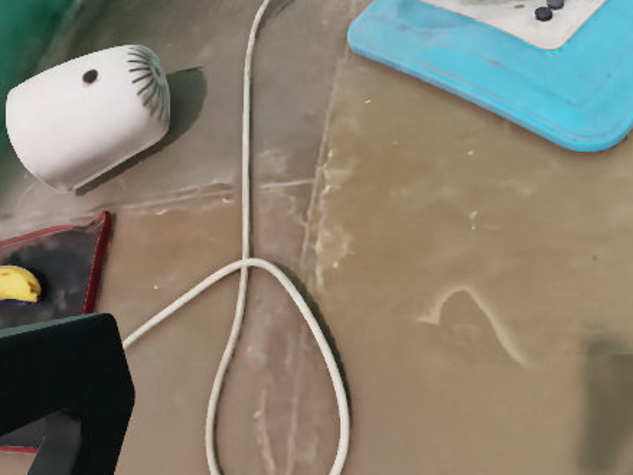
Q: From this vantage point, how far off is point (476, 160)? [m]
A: 0.416m.
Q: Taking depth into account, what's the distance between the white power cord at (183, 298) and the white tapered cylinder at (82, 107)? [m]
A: 0.192m.
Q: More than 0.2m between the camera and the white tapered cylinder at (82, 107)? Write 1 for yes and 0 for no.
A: 1
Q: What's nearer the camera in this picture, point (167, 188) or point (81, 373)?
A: Point (81, 373).
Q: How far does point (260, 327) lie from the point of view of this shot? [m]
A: 0.411m.
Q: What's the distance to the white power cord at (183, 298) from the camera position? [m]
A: 0.443m.
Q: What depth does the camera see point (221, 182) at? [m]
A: 0.500m.
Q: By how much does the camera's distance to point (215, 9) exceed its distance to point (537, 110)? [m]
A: 0.263m.
